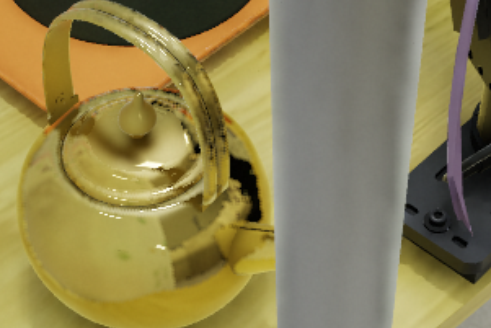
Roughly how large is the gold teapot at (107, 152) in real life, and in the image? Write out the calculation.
Real span ≈ 15.3 cm
Edge pixels: (42, 54), (214, 313)
Span in pixels = √((214 − 42)² + (313 − 54)²) = 311 px
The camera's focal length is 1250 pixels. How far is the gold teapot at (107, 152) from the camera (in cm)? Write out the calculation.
Distance from the camera = focal length × real span ÷ span in pixels = 1250 × 15.3 ÷ 311 = 61.5 cm
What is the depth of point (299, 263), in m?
0.226
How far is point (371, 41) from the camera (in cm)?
18.1
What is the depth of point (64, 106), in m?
0.641
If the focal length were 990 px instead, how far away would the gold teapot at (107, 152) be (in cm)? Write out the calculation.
Distance from the camera = focal length × real span ÷ span in pixels = 990 × 15.3 ÷ 311 = 48.7 cm
